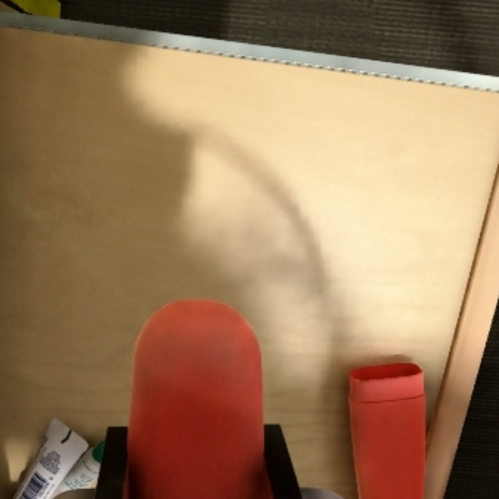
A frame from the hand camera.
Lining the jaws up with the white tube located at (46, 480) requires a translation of 8.3cm to the left and 12.0cm down.
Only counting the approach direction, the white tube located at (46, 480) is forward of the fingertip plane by 14.7cm.
